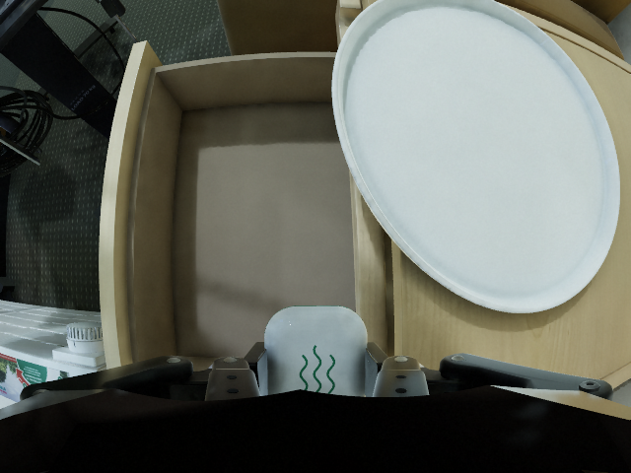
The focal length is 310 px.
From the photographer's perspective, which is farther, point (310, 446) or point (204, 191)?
point (204, 191)

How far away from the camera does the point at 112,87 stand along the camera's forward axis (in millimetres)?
930

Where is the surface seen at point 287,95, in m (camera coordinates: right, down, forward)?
(-0.035, -0.176, 0.354)

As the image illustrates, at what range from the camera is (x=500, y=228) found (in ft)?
0.568

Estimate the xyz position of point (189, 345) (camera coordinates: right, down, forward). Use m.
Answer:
(-0.149, 0.130, 0.328)

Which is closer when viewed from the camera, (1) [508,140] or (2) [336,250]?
(1) [508,140]

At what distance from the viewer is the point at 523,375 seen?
0.061 metres

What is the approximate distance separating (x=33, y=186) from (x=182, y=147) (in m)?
1.125

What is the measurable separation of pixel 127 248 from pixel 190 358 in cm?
15.1

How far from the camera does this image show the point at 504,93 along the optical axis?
0.604 ft

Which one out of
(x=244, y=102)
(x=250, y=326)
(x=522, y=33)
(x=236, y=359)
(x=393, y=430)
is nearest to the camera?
(x=393, y=430)

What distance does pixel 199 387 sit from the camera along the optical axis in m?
0.083

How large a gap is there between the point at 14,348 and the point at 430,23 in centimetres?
62.6

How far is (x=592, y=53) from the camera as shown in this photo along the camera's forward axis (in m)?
0.214

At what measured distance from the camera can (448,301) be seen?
176 mm

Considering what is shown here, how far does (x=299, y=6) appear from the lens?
32.1 centimetres

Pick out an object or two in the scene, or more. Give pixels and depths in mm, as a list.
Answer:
- white plate (536, 189): 177 mm

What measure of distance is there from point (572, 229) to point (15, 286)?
159.6 centimetres
